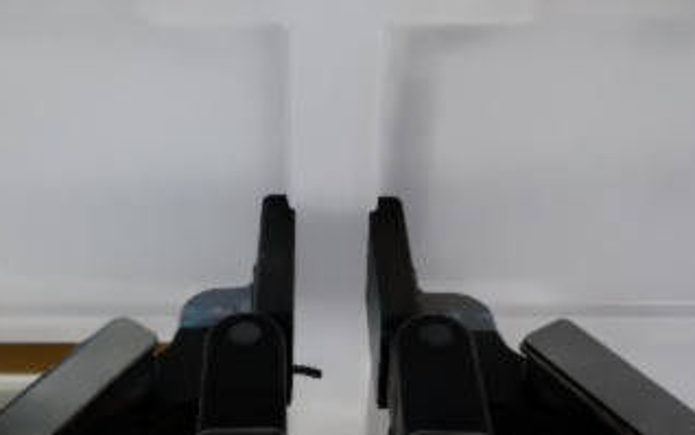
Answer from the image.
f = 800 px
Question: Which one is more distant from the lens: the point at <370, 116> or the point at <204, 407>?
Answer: the point at <370, 116>

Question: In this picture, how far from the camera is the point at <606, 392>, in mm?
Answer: roughly 112 mm

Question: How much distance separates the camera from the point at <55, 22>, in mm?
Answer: roughly 137 mm

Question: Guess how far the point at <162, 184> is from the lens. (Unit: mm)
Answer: roughly 157 mm

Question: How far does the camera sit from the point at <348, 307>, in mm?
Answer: roughly 167 mm

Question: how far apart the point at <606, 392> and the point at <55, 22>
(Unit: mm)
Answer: roughly 107 mm

